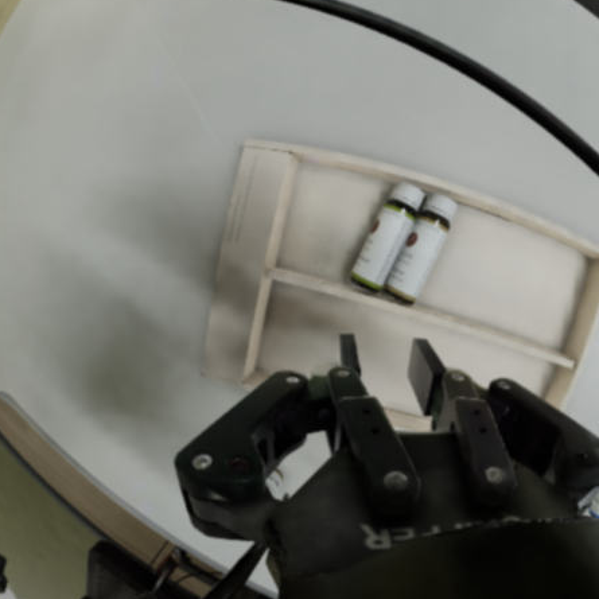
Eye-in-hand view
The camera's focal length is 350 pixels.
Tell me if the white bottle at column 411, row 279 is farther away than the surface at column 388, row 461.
Yep.
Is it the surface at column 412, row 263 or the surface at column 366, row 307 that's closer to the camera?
The surface at column 412, row 263.
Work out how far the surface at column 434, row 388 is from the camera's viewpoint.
Around 130 millimetres.
